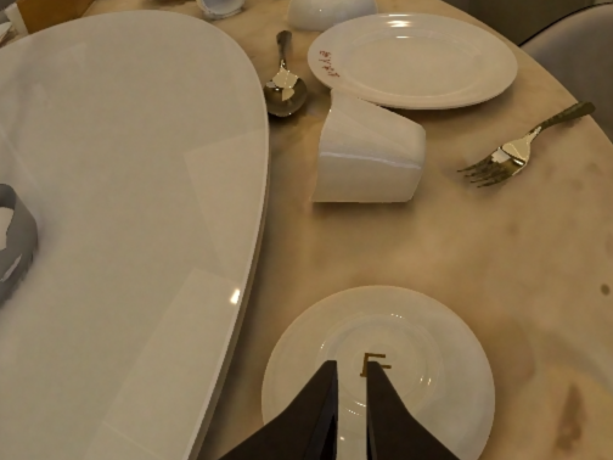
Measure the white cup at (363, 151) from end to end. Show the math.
True size ≈ 6.6 cm
Edges: (318, 144), (425, 162)
Size in the image = √((425 - 318)² + (162 - 144)²) = 109 px
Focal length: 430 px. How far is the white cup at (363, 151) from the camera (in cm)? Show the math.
Depth = focal length × true size / size in the image = 430 × 6.6 / 109 = 26.0 cm
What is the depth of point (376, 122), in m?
0.26
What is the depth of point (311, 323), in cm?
19.2
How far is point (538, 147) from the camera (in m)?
0.33
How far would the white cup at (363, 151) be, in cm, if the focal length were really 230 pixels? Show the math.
Depth = focal length × true size / size in the image = 230 × 6.6 / 109 = 13.9 cm
